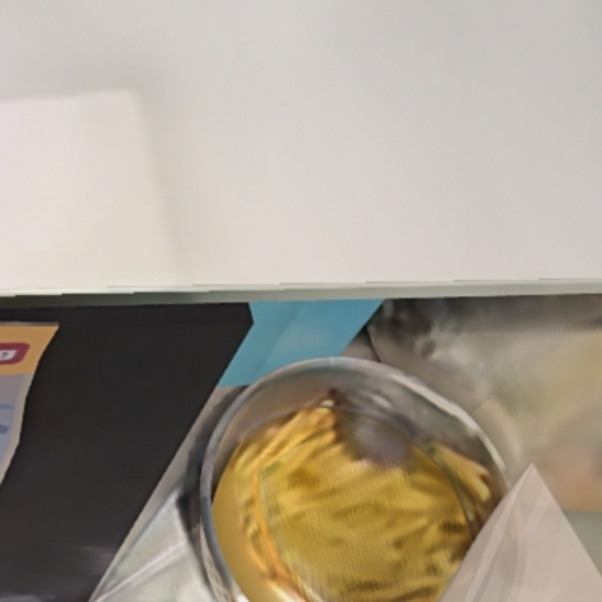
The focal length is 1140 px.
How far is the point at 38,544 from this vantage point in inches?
20.60

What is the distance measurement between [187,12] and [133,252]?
0.379 ft

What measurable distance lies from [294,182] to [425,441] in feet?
1.129

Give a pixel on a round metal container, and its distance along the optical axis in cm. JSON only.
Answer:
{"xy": [455, 431], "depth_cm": 70.4}

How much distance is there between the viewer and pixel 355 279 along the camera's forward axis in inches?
15.77

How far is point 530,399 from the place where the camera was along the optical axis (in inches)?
29.32

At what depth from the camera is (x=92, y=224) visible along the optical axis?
1.229ft

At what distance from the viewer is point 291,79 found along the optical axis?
0.443m

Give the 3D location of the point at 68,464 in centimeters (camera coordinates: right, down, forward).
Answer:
(-9.1, 6.5, 45.3)

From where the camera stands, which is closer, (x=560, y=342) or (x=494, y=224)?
(x=494, y=224)

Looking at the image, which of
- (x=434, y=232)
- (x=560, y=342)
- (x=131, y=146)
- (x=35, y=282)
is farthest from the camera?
(x=560, y=342)

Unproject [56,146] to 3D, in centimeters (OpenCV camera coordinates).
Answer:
(-8.1, -5.1, 38.7)

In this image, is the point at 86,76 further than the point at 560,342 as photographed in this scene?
No

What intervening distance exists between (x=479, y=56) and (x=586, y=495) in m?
0.365

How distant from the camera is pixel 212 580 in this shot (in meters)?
0.624

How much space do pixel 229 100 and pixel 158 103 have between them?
2.8 centimetres

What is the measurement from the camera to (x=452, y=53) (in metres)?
0.485

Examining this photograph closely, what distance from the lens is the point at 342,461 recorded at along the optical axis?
68.8 cm
